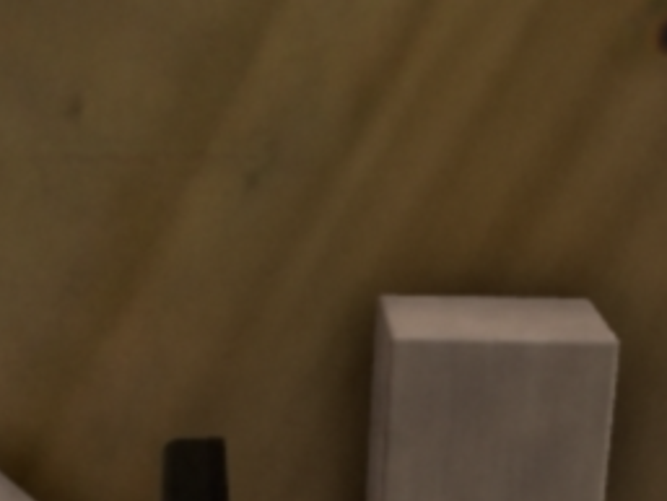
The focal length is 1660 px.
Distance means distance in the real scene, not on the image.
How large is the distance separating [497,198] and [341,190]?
18mm

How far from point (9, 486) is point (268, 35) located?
62 mm

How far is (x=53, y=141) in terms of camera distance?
0.188 meters

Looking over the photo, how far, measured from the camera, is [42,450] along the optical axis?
199 mm

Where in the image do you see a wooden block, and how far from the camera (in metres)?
(533, 458), 0.188 metres

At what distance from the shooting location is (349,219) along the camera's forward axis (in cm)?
19.4

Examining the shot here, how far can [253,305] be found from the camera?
0.642 feet

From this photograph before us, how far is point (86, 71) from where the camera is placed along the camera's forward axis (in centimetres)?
18.6

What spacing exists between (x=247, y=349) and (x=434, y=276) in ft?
0.077

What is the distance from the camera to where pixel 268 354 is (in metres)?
0.197

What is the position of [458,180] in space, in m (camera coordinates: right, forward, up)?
(0.014, 0.193, 0.008)

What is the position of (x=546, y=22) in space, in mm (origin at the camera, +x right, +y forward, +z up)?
(24, 189, 25)

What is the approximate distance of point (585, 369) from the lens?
18.5 centimetres

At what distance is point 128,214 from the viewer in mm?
191

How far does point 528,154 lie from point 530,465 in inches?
1.39
